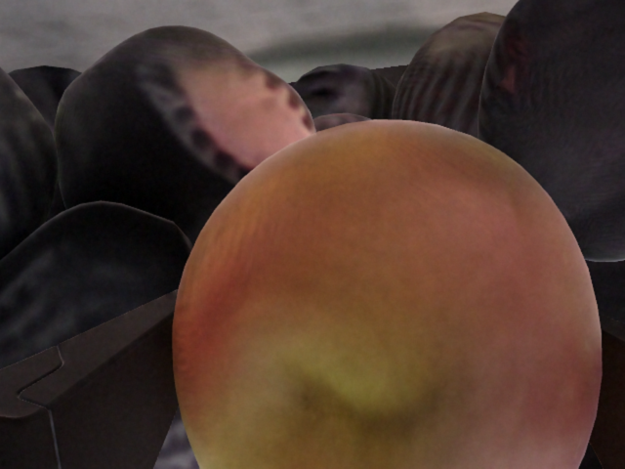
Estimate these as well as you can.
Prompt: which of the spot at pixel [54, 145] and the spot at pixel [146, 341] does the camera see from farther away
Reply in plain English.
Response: It's the spot at pixel [54, 145].

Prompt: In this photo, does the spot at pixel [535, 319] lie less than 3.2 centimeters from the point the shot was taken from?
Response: no

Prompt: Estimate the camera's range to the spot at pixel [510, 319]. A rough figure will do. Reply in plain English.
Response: The depth is 7 centimeters.

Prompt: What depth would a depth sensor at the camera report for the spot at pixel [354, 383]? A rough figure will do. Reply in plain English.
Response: It's about 7 centimeters away.

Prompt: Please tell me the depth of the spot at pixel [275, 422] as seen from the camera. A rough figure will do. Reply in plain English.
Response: Somewhere near 8 centimeters.

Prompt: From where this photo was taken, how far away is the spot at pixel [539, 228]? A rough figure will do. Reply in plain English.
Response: The camera is 8 centimeters from the spot at pixel [539, 228].

